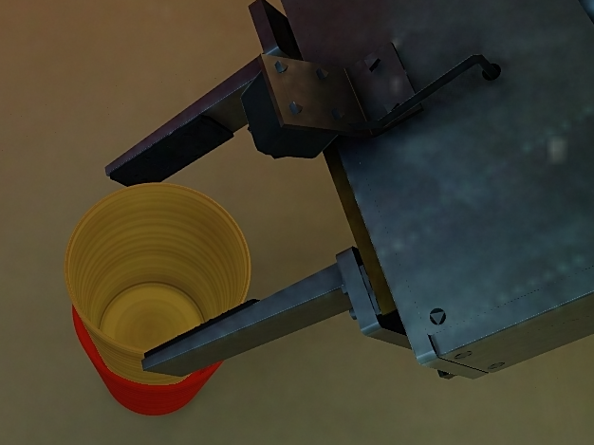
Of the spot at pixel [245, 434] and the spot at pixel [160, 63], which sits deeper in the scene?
The spot at pixel [160, 63].

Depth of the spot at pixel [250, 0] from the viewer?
0.562 m.

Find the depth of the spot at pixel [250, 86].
0.251 m.

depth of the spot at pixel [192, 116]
0.313 m.

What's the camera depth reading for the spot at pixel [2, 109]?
0.482 m.

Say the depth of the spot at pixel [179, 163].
0.335 m.

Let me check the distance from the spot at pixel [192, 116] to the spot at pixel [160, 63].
0.224 m.

